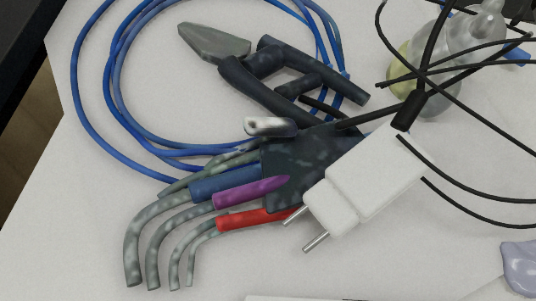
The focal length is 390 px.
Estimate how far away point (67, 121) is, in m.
0.28
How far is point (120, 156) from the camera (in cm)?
26.0
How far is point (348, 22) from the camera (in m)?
0.34
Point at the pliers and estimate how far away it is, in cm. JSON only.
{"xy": [212, 41], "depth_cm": 30.6}
